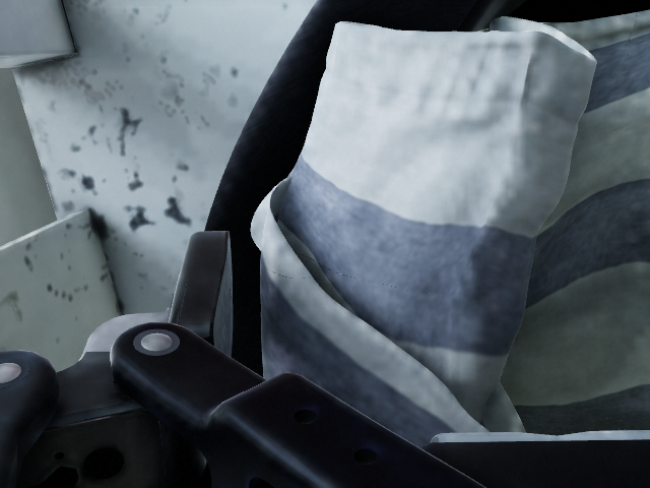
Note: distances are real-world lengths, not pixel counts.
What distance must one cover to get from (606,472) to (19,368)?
7.2 cm

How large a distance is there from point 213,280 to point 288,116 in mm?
50

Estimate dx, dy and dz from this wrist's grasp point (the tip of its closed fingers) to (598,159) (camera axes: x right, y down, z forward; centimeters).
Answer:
(3.5, -1.9, 0.8)

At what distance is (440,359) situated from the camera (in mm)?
155

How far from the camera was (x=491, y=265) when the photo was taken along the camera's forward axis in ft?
0.500

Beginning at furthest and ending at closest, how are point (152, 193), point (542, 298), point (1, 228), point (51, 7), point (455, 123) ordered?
point (1, 228)
point (152, 193)
point (51, 7)
point (542, 298)
point (455, 123)

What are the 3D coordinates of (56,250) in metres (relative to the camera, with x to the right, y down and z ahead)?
(-0.096, 0.002, 0.295)

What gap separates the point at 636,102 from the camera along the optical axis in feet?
0.570

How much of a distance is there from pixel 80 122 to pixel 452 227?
20.9 centimetres

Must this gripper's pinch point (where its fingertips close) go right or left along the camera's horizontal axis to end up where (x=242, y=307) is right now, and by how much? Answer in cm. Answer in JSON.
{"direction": "left", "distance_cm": 4.4}

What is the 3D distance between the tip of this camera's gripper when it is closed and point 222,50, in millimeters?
160

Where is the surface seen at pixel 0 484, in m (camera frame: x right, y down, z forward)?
(-0.034, 0.025, 0.086)

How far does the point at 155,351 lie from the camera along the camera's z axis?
0.108 m

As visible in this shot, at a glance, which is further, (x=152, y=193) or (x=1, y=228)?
(x=1, y=228)

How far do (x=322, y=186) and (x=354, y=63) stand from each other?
2.7cm

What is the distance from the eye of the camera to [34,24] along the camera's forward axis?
28.3 centimetres

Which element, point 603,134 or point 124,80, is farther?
point 124,80

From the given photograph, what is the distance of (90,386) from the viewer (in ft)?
0.364

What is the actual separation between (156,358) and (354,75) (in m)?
0.064

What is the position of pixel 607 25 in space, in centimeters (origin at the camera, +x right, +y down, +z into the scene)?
(6.0, -4.6, 17.4)

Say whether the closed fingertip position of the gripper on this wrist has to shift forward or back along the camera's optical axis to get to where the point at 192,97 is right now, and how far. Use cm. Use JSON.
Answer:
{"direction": "forward", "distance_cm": 13.6}

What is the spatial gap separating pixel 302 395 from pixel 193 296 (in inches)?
1.60

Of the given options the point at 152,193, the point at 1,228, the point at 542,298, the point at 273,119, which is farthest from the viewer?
the point at 1,228

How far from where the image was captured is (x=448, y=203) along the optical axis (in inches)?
5.78

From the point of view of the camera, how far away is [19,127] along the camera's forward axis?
1.380ft

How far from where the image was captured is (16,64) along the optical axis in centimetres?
30.8
